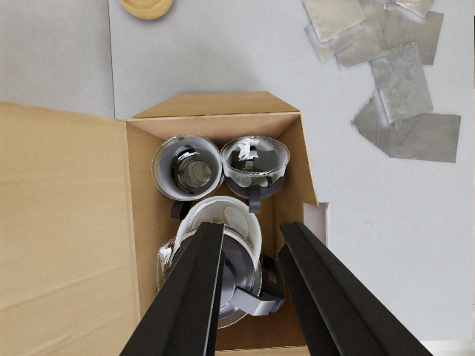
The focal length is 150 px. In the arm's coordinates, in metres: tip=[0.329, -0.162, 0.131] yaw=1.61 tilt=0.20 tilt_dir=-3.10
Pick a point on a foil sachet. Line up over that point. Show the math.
Foil sachet: pixel (407, 30)
Going straight down, the gripper lands at: (242, 195)
Gap right in the picture ≈ 0.269 m
Gap up in the picture ≈ 0.272 m
Picture right, in the arm's axes = (cos(yaw), sin(yaw)) = (cos(1.61), sin(1.61)) = (-0.039, 0.999)
Picture up, in the arm's axes = (-sin(yaw), cos(yaw)) = (-0.999, -0.039)
Move = gap right × picture right + gap up × picture up = 0.269 × (-0.039, 0.999) + 0.272 × (-0.999, -0.039) = (-0.282, 0.258) m
Target = tip + move = (0.329, -0.162) + (-0.282, 0.258) = (0.047, 0.096) m
Length of the move = √((-0.282)² + 0.258²) = 0.382 m
Lined up already (within 0.02 m)? 0.382 ≥ 0.02, so no
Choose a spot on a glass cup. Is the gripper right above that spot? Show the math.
Glass cup: pixel (189, 179)
Going straight down, the gripper lands at: (242, 195)
Gap right in the picture ≈ -0.072 m
Gap up in the picture ≈ 0.029 m
Picture right, in the arm's axes = (cos(yaw), sin(yaw)) = (cos(1.61), sin(1.61)) = (-0.039, 0.999)
Picture up, in the arm's axes = (-sin(yaw), cos(yaw)) = (-0.999, -0.039)
Move = gap right × picture right + gap up × picture up = -0.072 × (-0.039, 0.999) + 0.029 × (-0.999, -0.039) = (-0.026, -0.073) m
Target = tip + move = (0.329, -0.162) + (-0.026, -0.073) = (0.303, -0.235) m
Length of the move = √((-0.026)² + (-0.073)²) = 0.077 m
Lined up (within 0.02 m)? 0.077 ≥ 0.02, so no
